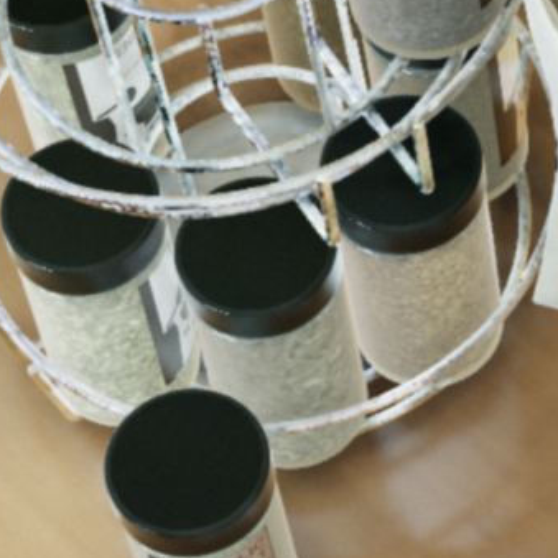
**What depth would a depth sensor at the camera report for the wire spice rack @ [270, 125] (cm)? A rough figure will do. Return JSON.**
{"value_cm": 108}

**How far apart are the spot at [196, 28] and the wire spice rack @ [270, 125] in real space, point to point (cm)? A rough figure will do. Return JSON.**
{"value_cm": 5}

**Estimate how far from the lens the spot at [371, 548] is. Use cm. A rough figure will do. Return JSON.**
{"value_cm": 101}

